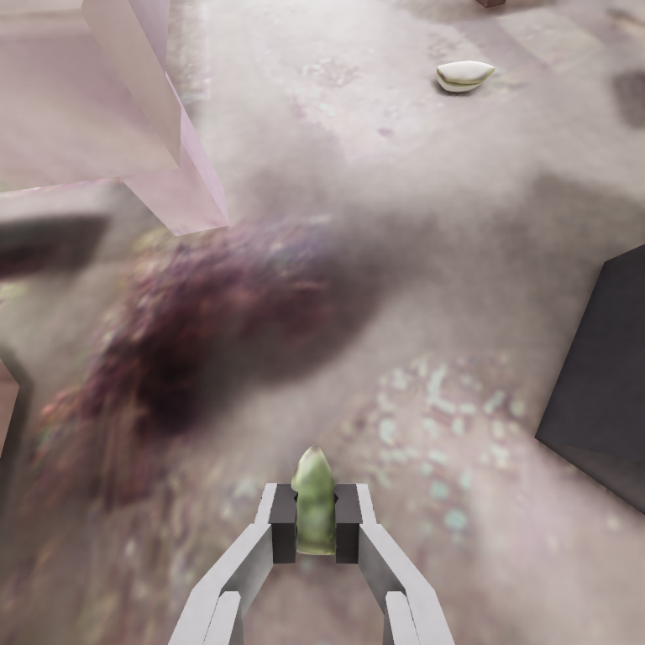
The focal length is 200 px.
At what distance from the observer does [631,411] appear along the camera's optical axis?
0.272 feet

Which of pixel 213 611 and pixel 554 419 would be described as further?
pixel 554 419

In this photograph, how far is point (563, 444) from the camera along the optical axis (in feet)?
0.32

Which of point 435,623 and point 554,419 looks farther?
point 554,419

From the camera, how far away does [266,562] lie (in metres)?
0.07

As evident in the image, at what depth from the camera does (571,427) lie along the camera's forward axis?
0.319 feet

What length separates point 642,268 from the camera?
117 mm

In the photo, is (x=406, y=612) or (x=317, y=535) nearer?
(x=406, y=612)

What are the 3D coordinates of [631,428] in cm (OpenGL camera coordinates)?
(12.2, -4.2, -8.0)

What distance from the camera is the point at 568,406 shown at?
0.10 metres

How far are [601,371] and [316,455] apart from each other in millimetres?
147

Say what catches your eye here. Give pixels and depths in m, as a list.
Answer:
- vegetable scrap [472,73]: 0.196 m

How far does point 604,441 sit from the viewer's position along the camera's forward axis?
8.4cm

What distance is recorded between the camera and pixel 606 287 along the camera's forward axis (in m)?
0.13

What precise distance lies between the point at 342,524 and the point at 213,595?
0.04 metres

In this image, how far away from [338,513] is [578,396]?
0.13 m

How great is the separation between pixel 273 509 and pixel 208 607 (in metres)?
0.03

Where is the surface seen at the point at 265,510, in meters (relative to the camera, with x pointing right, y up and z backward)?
(-0.021, -0.070, -0.076)
